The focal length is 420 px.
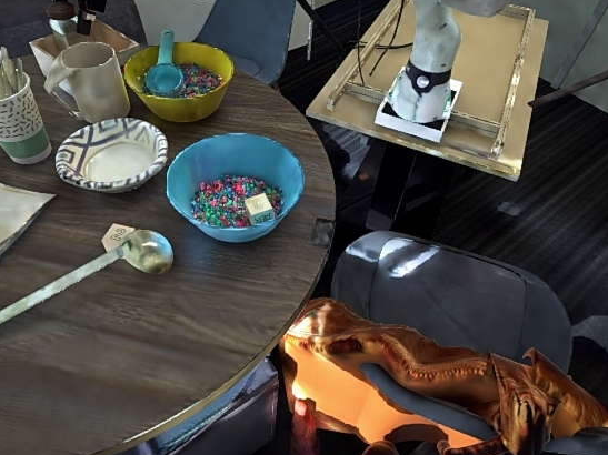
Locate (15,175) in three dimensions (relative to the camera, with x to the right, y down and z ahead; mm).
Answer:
(-419, -75, 606)

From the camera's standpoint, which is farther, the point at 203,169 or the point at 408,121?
the point at 408,121

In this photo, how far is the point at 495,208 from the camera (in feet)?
6.785

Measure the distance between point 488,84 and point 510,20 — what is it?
0.514 m

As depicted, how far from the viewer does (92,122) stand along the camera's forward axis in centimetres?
68.2

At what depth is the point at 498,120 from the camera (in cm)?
126.2

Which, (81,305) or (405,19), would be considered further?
(405,19)

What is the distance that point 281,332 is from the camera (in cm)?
48.3

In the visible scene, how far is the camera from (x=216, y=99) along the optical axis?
685 millimetres

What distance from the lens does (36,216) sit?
21.97 inches

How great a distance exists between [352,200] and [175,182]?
1.283m

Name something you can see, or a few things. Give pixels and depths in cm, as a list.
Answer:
- metal scoop (141, 250): 47.5 cm
- off-white container (89, 78): 62.2 cm
- yellow bowl (167, 107): 65.6 cm
- blue bowl (261, 150): 59.9 cm
- orange draped cloth (337, 352): 79.5 cm

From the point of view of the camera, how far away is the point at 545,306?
4.172 feet

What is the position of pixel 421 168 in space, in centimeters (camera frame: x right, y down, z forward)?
(53.5, -26.9, 191.7)

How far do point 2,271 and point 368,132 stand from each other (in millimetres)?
954

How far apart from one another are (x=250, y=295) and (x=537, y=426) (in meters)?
0.461

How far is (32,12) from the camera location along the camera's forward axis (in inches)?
59.11

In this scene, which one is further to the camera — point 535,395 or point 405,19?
point 405,19
